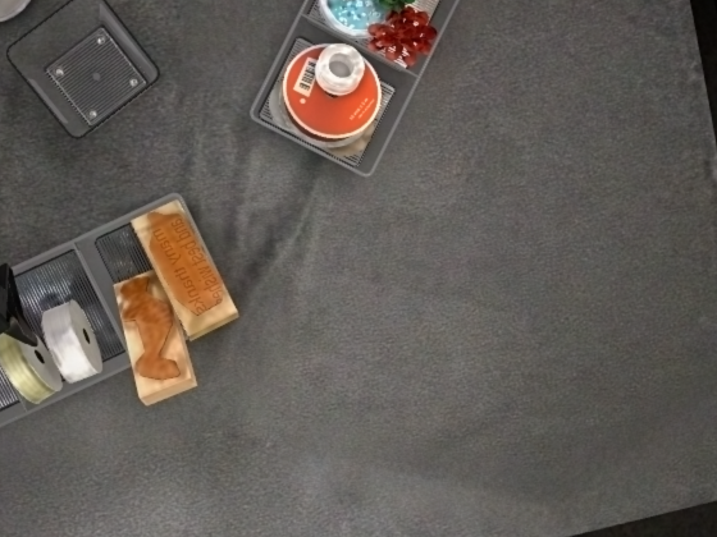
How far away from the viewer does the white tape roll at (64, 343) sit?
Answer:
0.775 m
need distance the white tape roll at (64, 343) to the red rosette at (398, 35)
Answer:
0.431 m
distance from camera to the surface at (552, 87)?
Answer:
0.908 m
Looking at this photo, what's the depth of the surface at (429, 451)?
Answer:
0.917 m
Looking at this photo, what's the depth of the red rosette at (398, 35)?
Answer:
0.821 m
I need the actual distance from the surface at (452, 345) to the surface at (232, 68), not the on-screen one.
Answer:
0.371 m
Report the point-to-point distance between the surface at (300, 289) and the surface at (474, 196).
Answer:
0.210 m
